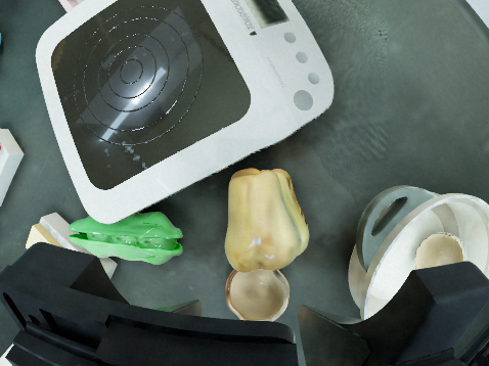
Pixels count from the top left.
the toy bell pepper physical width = 1.7 in
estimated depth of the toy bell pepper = 5.2 in
